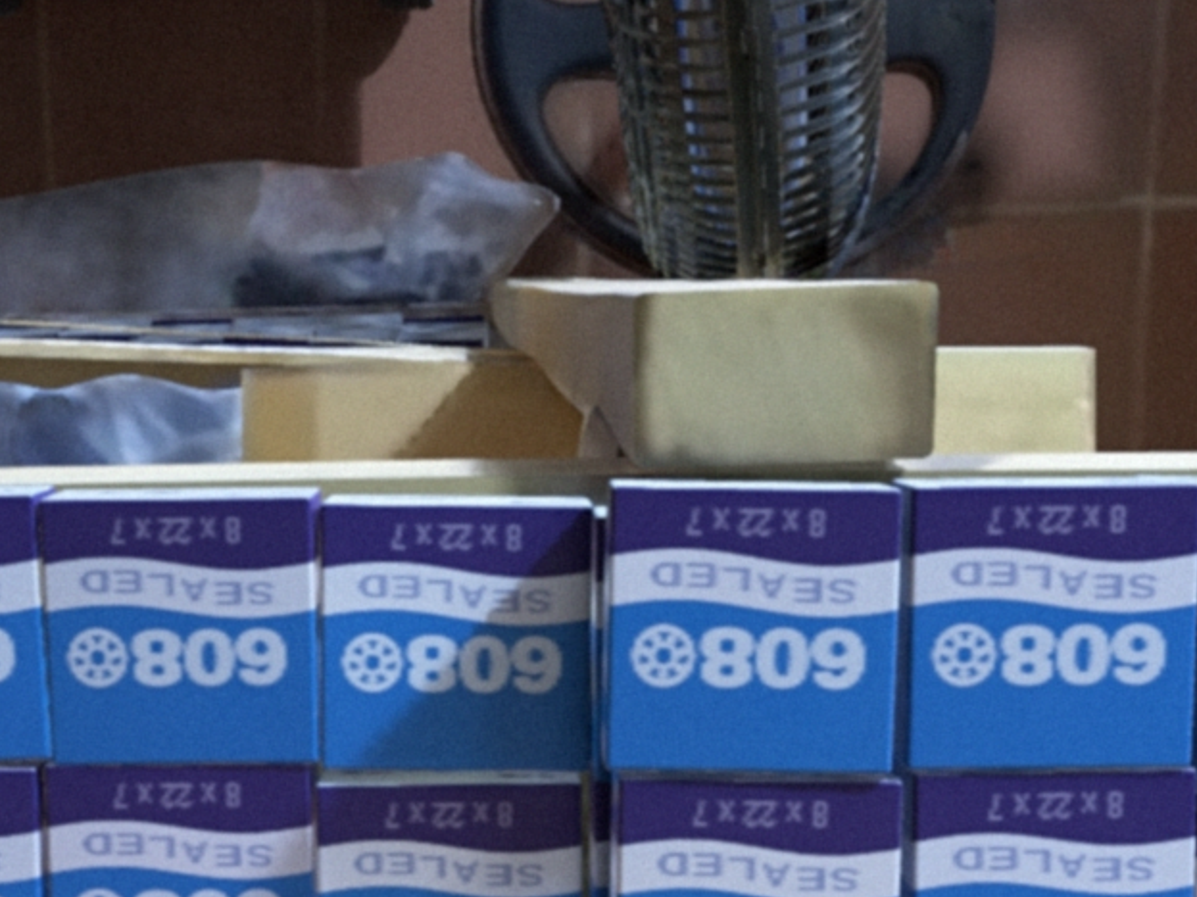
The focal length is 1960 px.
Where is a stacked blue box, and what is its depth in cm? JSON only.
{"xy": [788, 678], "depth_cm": 24.2}
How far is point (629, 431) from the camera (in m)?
0.267
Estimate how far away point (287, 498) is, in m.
0.253
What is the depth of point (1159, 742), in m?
0.243
